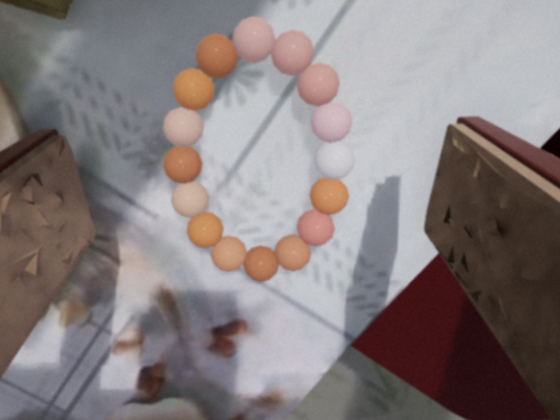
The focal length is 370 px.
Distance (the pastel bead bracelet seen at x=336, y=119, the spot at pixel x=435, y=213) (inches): 1
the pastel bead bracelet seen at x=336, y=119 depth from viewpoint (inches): 3
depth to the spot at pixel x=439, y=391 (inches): 17
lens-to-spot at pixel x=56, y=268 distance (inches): 2
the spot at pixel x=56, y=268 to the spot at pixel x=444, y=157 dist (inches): 3
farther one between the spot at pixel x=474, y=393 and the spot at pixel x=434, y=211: spot at pixel x=474, y=393
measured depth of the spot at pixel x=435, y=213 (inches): 3
